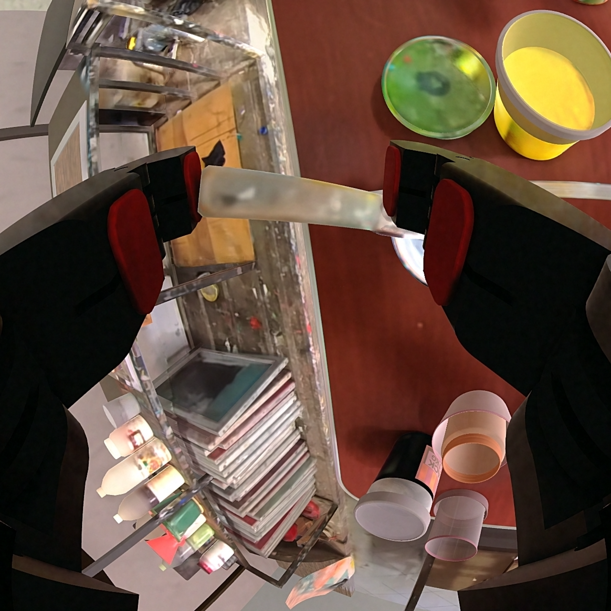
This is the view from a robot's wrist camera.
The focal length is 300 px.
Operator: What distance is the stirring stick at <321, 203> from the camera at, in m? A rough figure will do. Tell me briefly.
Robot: Roughly 0.17 m from the viewpoint.
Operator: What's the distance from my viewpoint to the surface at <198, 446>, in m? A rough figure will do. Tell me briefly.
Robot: 1.02 m.
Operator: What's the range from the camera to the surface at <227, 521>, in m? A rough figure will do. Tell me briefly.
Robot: Roughly 1.22 m.
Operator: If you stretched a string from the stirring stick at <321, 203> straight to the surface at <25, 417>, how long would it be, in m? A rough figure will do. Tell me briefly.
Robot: Looks like 0.17 m.
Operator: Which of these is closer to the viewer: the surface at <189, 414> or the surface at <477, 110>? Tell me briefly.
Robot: The surface at <477, 110>, it seems.
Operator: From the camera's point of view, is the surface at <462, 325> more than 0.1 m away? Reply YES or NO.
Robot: NO.
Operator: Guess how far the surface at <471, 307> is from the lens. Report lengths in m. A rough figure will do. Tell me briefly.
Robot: 0.07 m from the camera.
